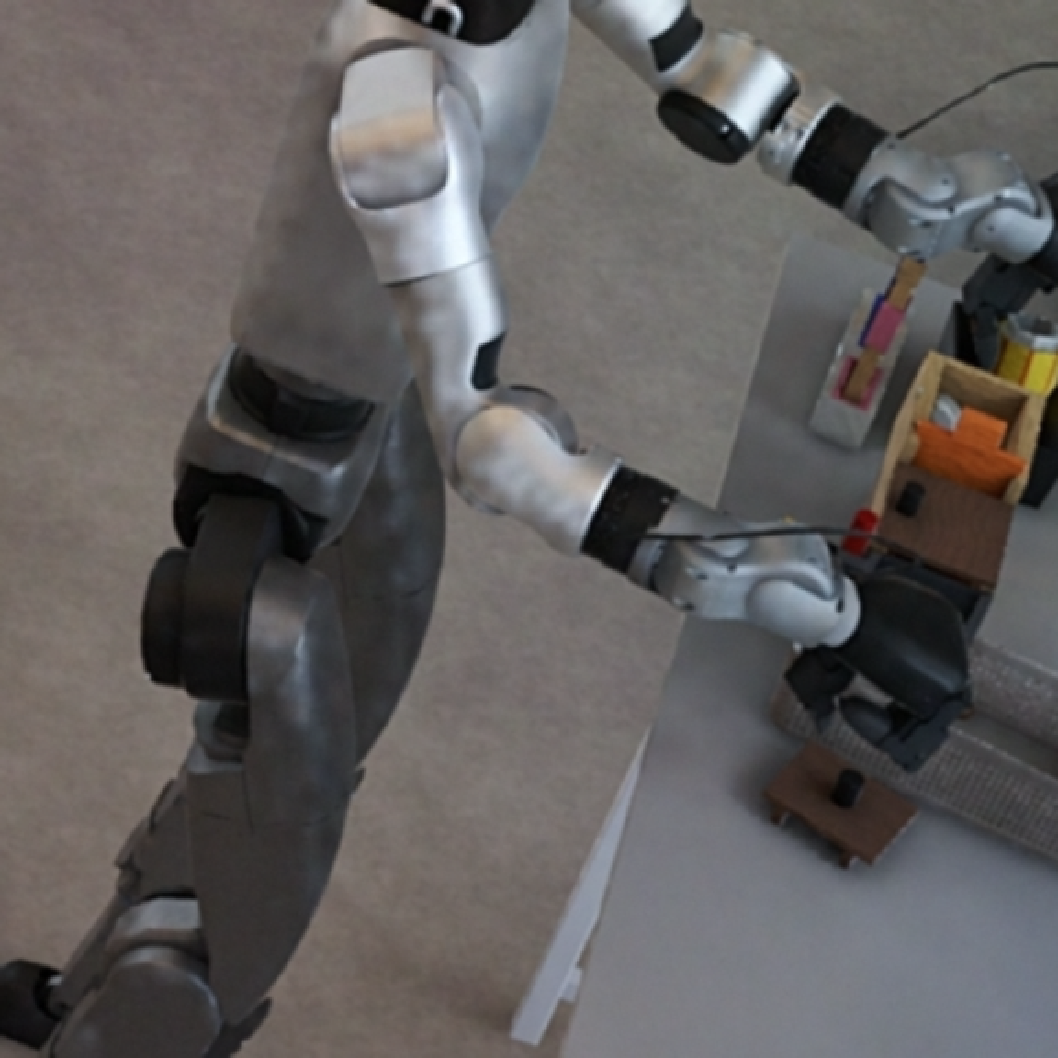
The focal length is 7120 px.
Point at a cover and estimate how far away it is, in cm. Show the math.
Location: (829, 788)
Endpoints: (780, 773), (890, 844)
Size in the image = √((890 - 780)² + (844 - 773)²) = 131 px
Real size ≈ 8.0 cm
Distance = focal length × real size / size in the image = 7120 × 8.0 / 131 = 434.8 cm
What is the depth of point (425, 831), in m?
5.317
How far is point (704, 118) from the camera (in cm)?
442.6
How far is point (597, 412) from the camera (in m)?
5.758
